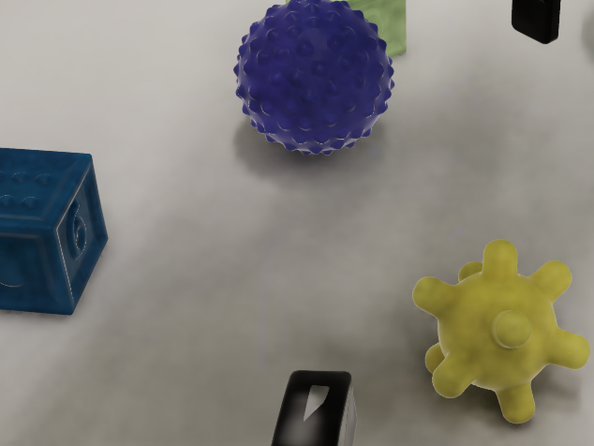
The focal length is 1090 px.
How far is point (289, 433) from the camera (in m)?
0.263
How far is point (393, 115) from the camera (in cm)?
63.7
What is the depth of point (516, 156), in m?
0.608
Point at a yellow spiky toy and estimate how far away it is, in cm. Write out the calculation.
Position in the image: (525, 334)
Endpoints: (483, 260), (524, 421)
Size in pixels = sqrt((524 - 483)^2 + (421 - 260)^2) = 166 px
True size ≈ 6.9 cm
Distance from the camera = focal length * true size / size in pixels = 1090 * 6.9 / 166 = 45.3 cm
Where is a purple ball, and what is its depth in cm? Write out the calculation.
Position in the image: (324, 104)
Endpoints: (238, 52), (390, 97)
Size in pixels = sqrt((390 - 238)^2 + (97 - 52)^2) = 159 px
True size ≈ 8.3 cm
Distance from the camera = focal length * true size / size in pixels = 1090 * 8.3 / 159 = 56.9 cm
